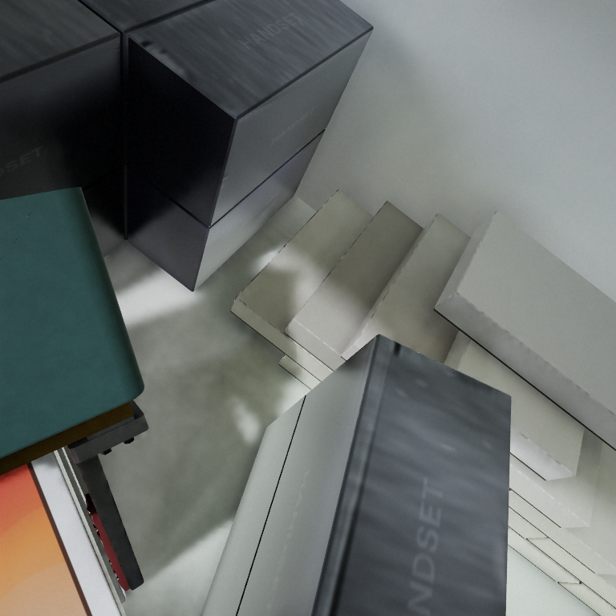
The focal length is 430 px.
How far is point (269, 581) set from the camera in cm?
19.1

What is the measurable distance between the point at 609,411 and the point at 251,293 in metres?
0.270

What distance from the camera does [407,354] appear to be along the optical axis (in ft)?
0.658

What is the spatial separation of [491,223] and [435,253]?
0.054 m

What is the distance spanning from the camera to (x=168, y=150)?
0.279 meters

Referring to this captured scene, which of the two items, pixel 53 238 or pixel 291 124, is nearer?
pixel 53 238

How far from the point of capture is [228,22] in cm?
27.0

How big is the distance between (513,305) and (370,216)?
0.189 m

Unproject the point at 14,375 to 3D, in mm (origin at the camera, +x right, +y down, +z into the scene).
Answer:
(-89, 20, 130)

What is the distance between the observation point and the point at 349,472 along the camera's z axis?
0.165 metres

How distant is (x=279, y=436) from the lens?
0.300m

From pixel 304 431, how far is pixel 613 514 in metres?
0.287

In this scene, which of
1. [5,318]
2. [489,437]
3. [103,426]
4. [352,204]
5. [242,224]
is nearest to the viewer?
[5,318]

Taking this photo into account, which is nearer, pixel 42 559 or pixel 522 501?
pixel 42 559

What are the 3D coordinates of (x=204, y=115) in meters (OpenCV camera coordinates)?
(-0.058, -0.108, 0.243)

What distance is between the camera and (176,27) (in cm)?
24.9

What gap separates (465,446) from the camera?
7.42 inches
